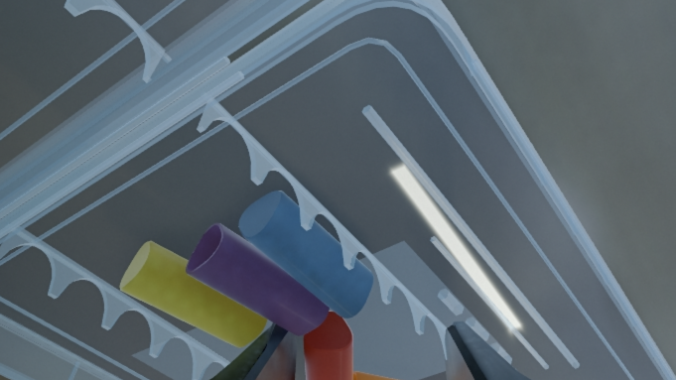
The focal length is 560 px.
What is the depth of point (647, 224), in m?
0.128
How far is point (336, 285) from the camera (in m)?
0.121
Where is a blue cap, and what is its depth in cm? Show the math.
Pixel: (327, 267)
Edges: (252, 204), (364, 305)
Size in the image = sqrt((364 - 252)**2 + (305 - 204)**2) = 151 px
True size ~ 3.4 cm
Depth = focal length * true size / size in the image = 560 * 3.4 / 151 = 12.6 cm
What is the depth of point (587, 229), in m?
0.129
